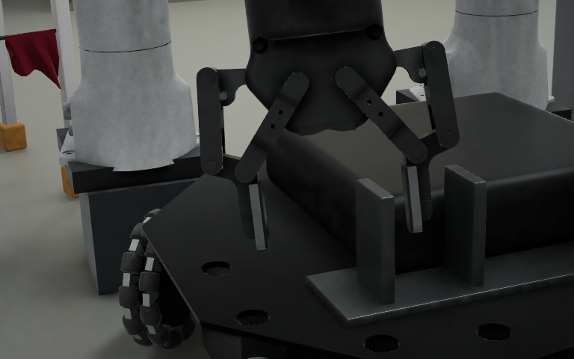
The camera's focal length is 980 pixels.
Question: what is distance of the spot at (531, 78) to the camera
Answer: 1310 millimetres

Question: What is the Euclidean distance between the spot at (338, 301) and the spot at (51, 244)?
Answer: 688 millimetres

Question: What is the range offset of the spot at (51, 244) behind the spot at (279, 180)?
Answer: 338 millimetres

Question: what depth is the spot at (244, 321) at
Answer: 850 millimetres

